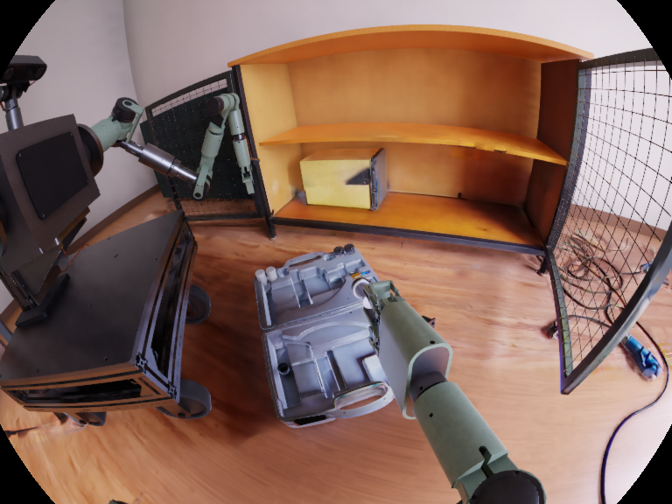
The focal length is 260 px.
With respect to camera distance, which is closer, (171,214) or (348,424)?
(348,424)

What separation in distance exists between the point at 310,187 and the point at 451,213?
0.622 metres

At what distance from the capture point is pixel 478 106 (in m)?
0.846

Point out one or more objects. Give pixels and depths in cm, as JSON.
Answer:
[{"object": "yellow box", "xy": [367, 184], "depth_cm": 101.5}, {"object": "wire mesh door", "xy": [612, 338], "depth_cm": 22.9}]

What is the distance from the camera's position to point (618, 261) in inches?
28.69

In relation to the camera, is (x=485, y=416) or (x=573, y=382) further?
(x=485, y=416)

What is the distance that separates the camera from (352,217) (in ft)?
3.464

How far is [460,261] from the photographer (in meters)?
0.916

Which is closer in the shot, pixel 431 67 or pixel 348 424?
pixel 348 424

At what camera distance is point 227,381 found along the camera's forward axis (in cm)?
61.7

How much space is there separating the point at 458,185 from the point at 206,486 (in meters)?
1.411

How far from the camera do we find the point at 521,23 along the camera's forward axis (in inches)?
25.62

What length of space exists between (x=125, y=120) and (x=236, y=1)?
1286mm

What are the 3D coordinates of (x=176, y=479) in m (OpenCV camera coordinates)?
(-0.387, 0.550, 0.371)

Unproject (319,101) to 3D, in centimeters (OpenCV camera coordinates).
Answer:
(-7.7, -70.9, 108.9)

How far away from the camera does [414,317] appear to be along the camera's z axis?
248 millimetres

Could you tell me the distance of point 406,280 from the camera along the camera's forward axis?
0.874m

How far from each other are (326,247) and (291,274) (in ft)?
0.919
